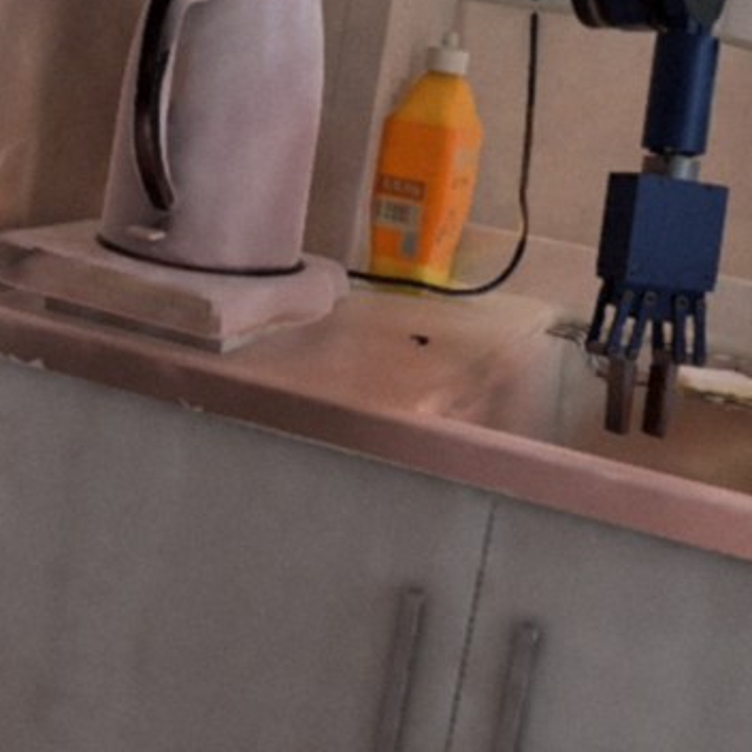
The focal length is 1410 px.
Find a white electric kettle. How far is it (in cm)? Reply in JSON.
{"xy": [205, 77], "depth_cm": 103.7}
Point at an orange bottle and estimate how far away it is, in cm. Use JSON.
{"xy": [405, 177], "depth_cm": 135.5}
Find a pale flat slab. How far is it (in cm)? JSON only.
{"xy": [101, 297], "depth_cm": 103.4}
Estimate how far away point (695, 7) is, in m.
1.05
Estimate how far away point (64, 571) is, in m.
1.06
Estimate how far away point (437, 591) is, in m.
0.95
